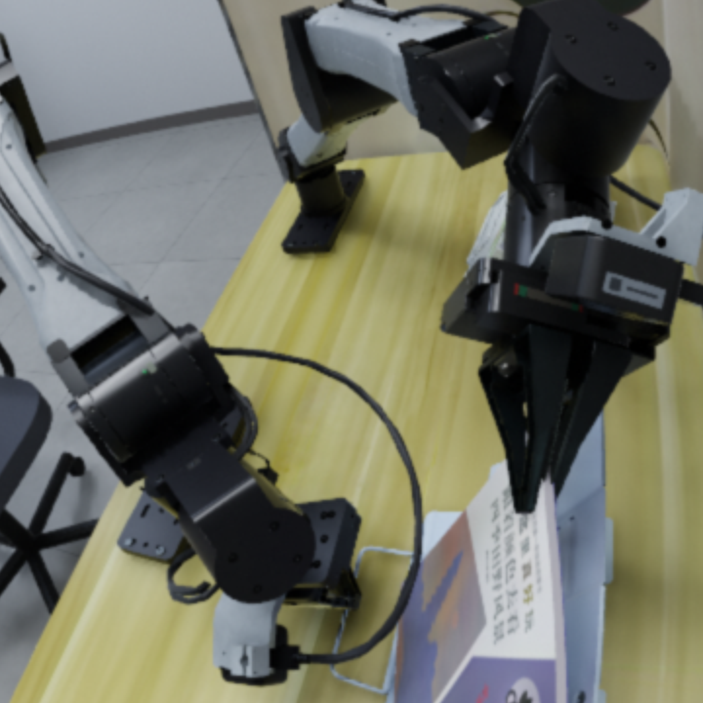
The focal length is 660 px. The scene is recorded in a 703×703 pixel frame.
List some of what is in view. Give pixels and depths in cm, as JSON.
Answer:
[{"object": "picture book", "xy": [461, 649], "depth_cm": 31.8}]

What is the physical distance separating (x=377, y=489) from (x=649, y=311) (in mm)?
401

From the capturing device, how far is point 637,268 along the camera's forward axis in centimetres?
21.5

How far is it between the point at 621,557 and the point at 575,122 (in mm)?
358

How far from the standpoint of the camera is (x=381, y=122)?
1004mm

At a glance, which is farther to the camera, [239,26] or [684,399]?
[239,26]

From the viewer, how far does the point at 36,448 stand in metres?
1.19

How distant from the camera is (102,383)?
33.2 cm

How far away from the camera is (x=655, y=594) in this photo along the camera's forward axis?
0.45 meters

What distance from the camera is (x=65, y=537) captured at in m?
1.42

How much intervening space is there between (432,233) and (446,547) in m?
0.54

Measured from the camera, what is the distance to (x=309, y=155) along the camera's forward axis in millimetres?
765

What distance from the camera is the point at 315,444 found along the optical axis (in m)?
0.64

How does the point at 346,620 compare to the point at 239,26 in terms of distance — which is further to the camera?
the point at 239,26

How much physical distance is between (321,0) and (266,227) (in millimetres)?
355

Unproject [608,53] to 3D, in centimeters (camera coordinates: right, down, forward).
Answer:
(11.2, -12.7, 24.9)

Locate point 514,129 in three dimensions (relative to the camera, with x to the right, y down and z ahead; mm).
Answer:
(92, -123, 344)
